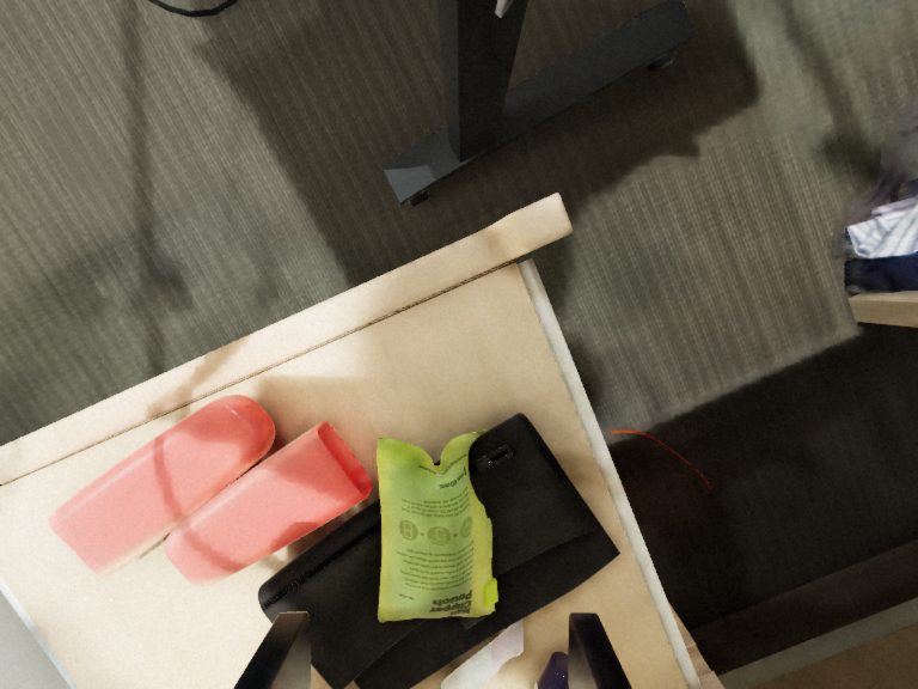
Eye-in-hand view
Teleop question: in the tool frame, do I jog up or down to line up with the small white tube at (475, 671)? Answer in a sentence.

In the end effector's frame, pointing straight at the small white tube at (475, 671) requires the gripper to move down.

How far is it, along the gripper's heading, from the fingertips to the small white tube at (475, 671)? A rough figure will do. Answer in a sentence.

The forward offset of the small white tube at (475, 671) from the gripper's fingertips along the approach axis is 4 inches.

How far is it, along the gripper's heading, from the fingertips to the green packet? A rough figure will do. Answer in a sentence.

The forward offset of the green packet from the gripper's fingertips along the approach axis is 3 inches.

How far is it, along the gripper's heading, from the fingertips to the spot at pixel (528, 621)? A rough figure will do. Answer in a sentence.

The forward offset of the spot at pixel (528, 621) from the gripper's fingertips along the approach axis is 4 inches.

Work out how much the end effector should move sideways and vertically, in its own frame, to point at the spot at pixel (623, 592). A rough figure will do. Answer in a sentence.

In gripper coordinates, pointing the fingers straight at the spot at pixel (623, 592) calls for a shift of 4 inches to the right and 3 inches down.

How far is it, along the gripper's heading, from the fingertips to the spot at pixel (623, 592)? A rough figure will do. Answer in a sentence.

The forward offset of the spot at pixel (623, 592) from the gripper's fingertips along the approach axis is 4 inches.

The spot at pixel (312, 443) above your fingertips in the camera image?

Yes.

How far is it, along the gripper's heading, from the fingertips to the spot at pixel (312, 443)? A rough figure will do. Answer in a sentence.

The forward offset of the spot at pixel (312, 443) from the gripper's fingertips along the approach axis is 3 inches.

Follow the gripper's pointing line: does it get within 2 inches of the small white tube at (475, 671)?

No

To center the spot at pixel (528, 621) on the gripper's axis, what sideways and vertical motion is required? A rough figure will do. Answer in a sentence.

The sideways and vertical offset from the gripper's axis to the spot at pixel (528, 621) is 2 inches to the right and 3 inches down.

